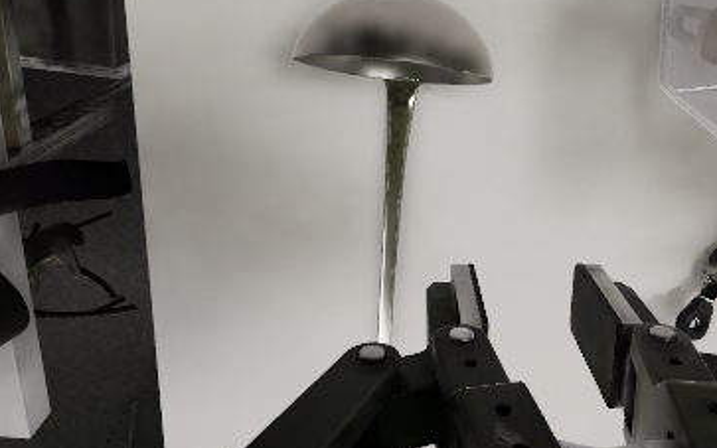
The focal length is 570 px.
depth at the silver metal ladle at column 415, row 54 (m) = 0.211
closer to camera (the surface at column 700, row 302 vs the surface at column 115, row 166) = surface at column 700, row 302
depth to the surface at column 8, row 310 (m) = 0.359
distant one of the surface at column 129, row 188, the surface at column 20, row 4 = surface at column 20, row 4
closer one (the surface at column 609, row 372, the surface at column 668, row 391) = surface at column 668, row 391
